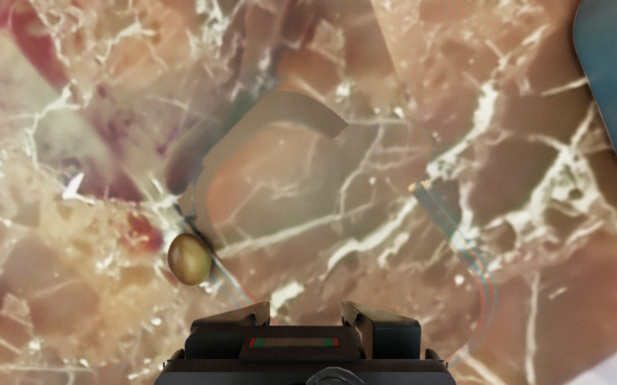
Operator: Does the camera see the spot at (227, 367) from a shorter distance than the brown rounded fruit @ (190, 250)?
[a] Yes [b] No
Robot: [a]
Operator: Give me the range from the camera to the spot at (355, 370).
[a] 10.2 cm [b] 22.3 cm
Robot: [a]
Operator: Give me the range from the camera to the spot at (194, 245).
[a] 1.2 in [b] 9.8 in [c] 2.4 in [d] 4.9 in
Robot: [b]
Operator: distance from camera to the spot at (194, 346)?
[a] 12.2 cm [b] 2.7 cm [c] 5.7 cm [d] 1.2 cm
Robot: [a]
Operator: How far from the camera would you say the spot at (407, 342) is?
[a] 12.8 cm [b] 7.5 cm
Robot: [a]
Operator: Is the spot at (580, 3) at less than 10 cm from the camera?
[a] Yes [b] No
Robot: [b]
